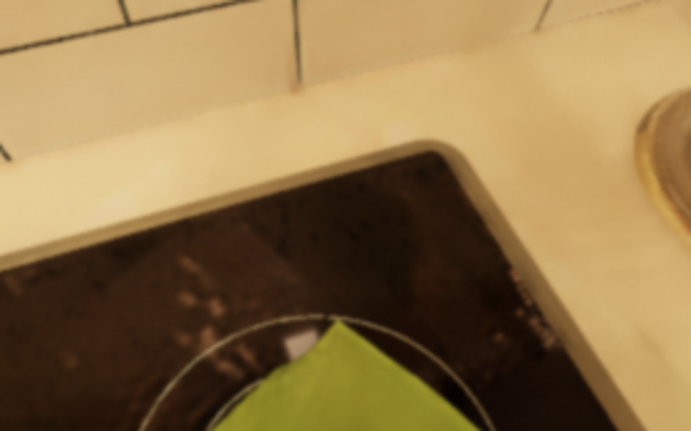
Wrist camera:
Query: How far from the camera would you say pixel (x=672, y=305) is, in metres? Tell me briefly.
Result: 0.144 m.
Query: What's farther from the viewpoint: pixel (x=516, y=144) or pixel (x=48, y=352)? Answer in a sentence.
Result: Pixel (x=516, y=144) is further.
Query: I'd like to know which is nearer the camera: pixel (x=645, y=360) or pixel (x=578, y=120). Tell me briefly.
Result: Looks like pixel (x=645, y=360).
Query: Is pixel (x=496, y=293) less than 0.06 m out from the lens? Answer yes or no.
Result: No
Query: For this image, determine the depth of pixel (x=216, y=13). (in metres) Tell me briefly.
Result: Roughly 0.150 m.
